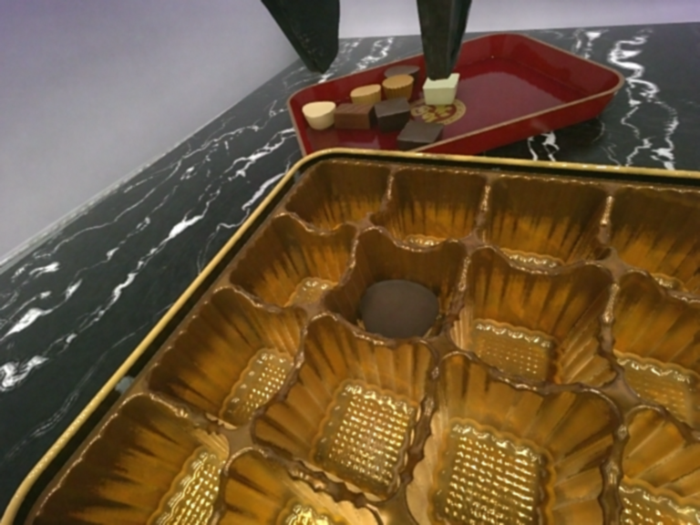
How far does the dark square chocolate at (396, 116) lie from the point of view of this shot? Measure in mm. Return JSON.
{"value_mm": 275}
need width of the white teardrop chocolate at (322, 120)
Measure in mm. Return JSON.
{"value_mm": 26}
Straight-line distance, the dark square chocolate at (396, 116) to the white teardrop chocolate at (322, 120)? Measure in mm. Return JSON.
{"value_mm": 67}
Give me the range from the camera to the white teardrop chocolate at (322, 120). Measure in mm. Return JSON.
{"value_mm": 300}
Estimate how far from the lens the brown rectangular chocolate at (342, 115) is. Measure in mm. Return JSON.
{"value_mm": 297}
